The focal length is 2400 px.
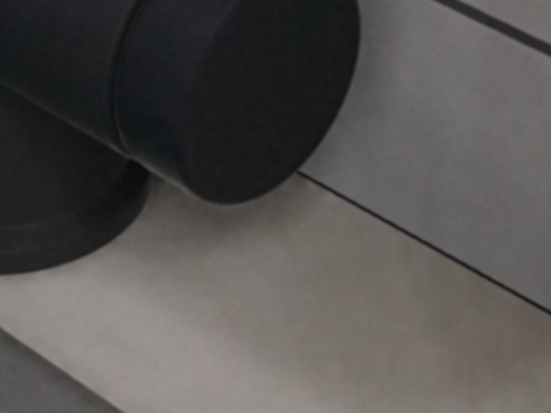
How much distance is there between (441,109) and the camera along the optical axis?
28.0 cm

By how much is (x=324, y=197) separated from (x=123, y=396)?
0.142 ft

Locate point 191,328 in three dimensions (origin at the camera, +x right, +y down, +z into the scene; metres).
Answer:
(-0.010, 0.014, 0.282)

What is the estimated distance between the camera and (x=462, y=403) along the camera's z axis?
0.271 metres

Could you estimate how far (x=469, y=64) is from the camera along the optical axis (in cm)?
27.3

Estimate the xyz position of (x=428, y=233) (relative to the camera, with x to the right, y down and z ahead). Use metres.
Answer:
(0.019, 0.003, 0.292)

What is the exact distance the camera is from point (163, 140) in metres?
0.248

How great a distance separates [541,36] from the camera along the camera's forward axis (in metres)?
0.262

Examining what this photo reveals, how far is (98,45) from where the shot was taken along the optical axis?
0.251 m

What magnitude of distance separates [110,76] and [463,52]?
0.145 feet

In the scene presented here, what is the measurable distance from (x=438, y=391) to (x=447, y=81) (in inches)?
1.40

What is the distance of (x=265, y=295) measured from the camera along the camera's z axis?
0.286 metres

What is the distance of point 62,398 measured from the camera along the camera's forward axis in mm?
265

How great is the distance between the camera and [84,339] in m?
0.280

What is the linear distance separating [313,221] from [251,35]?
0.177ft

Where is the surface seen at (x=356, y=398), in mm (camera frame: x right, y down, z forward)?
(9, 22, 272)
